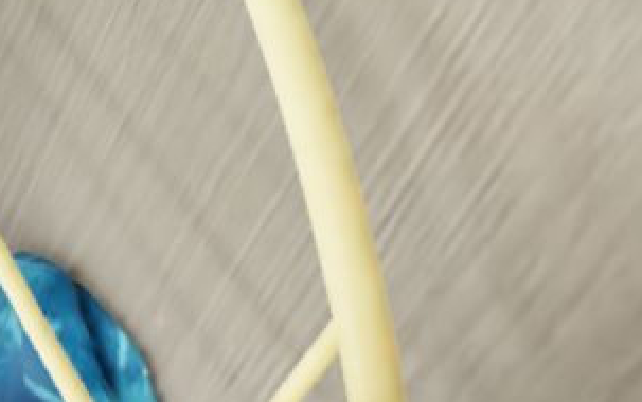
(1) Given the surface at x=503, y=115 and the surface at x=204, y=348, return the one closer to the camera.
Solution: The surface at x=503, y=115
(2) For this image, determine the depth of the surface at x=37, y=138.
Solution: Roughly 30.0 cm
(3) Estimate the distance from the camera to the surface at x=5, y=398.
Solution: Roughly 28.1 cm
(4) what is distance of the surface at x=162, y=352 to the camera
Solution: Roughly 24.7 cm
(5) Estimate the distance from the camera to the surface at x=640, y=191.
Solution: Roughly 14.9 cm
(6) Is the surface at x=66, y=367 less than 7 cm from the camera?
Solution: No
